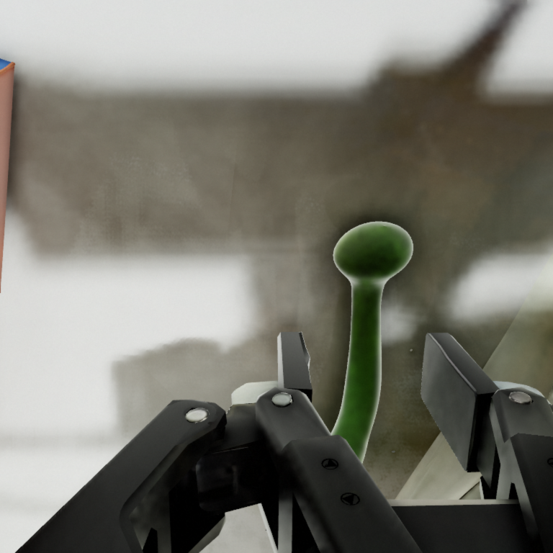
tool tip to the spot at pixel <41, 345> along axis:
0.5 in
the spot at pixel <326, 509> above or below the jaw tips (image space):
below
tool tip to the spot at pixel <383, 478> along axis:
1.4 in
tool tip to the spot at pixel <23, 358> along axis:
0.5 in
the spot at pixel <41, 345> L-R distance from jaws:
left: 3.9 in
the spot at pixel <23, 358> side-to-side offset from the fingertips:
left: 4.2 in
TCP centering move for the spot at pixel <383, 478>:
right: 0.7 in, down: 2.7 in
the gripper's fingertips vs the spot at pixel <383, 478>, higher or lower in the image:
higher
